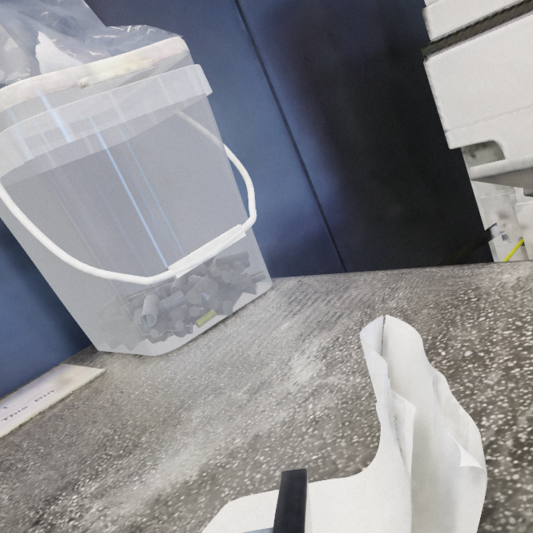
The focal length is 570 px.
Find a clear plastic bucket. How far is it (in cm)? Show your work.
Position in the image: (159, 222)
Edge pixels: (74, 86), (186, 342)
Apparent size = sqrt((186 - 74)^2 + (342 - 86)^2) = 279 px
Physical size: about 23.2 cm
Depth = focal length * physical size / apparent size = 570 * 23.2 / 279 = 47.4 cm
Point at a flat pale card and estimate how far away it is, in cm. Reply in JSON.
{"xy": [75, 377], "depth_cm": 57.8}
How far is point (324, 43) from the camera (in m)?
0.930
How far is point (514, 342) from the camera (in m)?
0.310
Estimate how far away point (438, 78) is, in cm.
74.8
